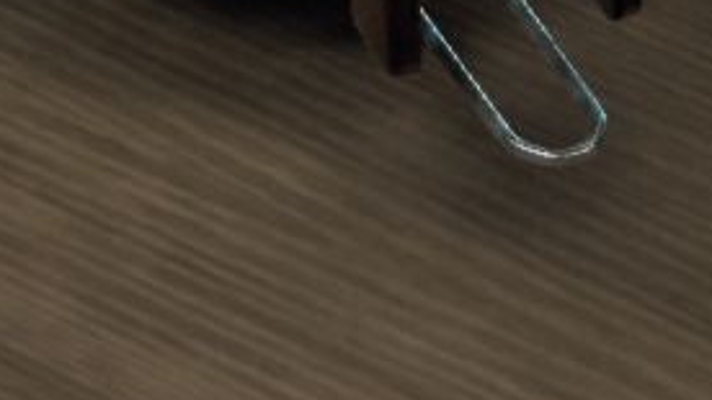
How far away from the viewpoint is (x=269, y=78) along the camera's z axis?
0.641 m

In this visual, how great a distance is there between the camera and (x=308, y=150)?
0.624 meters

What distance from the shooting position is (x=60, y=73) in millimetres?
643

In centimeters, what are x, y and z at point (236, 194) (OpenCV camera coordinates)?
(-2.3, -0.1, 61.4)

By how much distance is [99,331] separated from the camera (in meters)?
0.586

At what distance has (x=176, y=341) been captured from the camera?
1.915ft

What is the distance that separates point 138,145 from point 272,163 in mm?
28

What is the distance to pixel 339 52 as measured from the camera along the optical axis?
2.121ft

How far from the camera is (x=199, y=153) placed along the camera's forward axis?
624 mm

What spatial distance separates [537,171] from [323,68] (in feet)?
0.175

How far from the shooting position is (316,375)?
0.577 meters

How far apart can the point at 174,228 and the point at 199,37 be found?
0.059 meters

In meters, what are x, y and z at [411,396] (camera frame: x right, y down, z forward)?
(0.010, 0.036, 0.573)

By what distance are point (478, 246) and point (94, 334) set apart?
76 mm

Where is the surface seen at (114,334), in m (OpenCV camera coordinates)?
(-0.045, 0.025, 0.586)

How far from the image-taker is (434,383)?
1.887ft
